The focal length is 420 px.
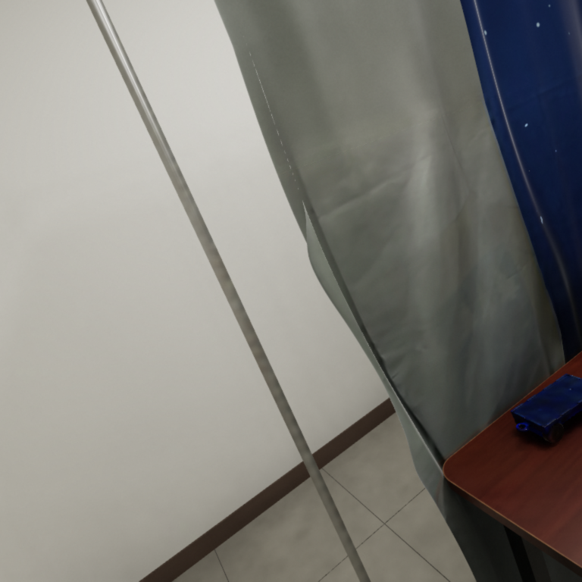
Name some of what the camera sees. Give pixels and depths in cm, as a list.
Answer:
- blue toy train wagon [544,416]: 75.0 cm

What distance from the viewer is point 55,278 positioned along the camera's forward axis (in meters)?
1.545

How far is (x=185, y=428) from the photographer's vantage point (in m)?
1.787

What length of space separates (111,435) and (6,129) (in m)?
1.176

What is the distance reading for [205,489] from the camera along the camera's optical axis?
72.53 inches

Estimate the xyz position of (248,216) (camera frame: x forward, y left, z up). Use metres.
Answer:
(1.848, 0.188, 0.327)

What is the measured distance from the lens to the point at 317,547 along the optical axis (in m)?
1.662

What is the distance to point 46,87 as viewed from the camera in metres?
1.495

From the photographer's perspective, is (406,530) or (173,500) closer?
(406,530)

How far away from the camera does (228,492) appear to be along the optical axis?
74.37 inches

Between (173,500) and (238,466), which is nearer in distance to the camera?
(173,500)

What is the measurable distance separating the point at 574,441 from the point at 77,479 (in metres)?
1.649

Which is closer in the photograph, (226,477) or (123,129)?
(123,129)

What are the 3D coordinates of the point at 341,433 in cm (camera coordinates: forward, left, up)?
(212.4, -25.4, -72.0)

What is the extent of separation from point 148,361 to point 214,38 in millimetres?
1353

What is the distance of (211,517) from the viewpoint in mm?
1863

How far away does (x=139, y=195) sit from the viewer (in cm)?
165.0

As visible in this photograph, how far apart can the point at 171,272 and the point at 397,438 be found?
1.332 metres
